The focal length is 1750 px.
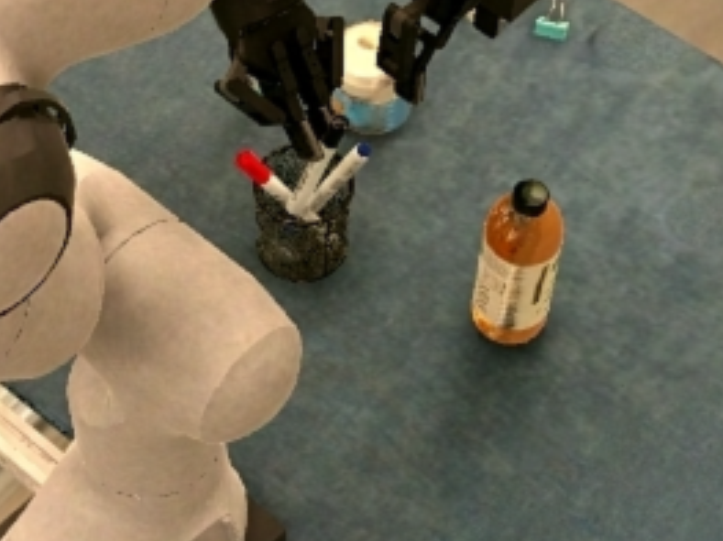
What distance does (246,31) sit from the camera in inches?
54.12

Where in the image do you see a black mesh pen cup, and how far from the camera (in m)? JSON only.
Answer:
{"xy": [301, 259], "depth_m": 1.548}

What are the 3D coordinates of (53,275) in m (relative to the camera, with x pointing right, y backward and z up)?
(-0.171, -0.972, -0.003)

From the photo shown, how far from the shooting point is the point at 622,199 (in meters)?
1.65

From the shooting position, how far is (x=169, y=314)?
3.545ft

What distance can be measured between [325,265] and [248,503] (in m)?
0.25

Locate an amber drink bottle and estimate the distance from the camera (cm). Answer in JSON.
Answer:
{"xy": [523, 251], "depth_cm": 142.7}

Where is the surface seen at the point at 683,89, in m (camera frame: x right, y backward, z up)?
(0.316, -1.723, 0.178)

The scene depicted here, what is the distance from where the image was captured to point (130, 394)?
1.11 metres

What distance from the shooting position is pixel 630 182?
165.6cm

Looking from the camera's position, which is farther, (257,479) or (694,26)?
(694,26)

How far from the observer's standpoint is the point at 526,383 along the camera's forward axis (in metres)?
1.53

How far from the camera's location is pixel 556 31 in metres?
1.75

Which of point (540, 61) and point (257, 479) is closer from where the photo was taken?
point (257, 479)

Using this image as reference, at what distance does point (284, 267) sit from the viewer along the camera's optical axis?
158.4cm

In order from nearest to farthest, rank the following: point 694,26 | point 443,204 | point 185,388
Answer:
point 185,388 → point 443,204 → point 694,26

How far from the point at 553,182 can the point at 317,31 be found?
0.33 meters

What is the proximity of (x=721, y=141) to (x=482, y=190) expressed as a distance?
242 millimetres

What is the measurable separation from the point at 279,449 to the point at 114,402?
34.5cm
